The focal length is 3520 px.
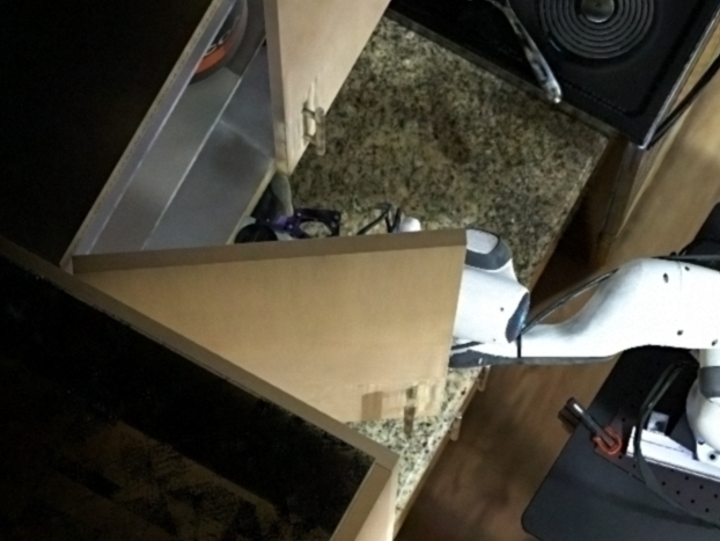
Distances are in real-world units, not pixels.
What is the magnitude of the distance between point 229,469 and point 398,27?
51.04 inches

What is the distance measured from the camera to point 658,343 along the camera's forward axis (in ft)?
14.80

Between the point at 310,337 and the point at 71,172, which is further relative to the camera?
the point at 310,337

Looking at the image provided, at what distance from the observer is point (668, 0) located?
5305 mm

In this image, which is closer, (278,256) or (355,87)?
(278,256)

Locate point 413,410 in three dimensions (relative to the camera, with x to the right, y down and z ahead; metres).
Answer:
(0.067, 0.175, 4.396)

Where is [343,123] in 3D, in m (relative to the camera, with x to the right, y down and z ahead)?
(-0.025, -0.222, 5.316)

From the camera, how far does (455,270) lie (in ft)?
12.23

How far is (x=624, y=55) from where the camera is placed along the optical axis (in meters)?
5.29

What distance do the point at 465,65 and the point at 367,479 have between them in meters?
1.85

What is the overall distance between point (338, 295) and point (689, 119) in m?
2.55

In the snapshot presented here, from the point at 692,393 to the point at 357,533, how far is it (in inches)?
70.20

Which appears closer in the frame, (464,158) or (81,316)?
(81,316)

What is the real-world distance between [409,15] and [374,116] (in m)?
0.16

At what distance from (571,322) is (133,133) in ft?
3.57

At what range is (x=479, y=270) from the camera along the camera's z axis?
440.7 centimetres

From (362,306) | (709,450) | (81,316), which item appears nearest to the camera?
(81,316)

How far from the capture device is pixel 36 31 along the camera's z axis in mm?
3621

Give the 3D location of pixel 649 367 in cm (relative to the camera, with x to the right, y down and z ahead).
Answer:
(44.0, 14.8, 534.5)

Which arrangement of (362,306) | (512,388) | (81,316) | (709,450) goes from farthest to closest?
(512,388) > (709,450) > (362,306) > (81,316)

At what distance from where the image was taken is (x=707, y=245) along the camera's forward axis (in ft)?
17.69

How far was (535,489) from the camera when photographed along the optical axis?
6.13 metres

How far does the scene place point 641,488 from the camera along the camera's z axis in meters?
5.32
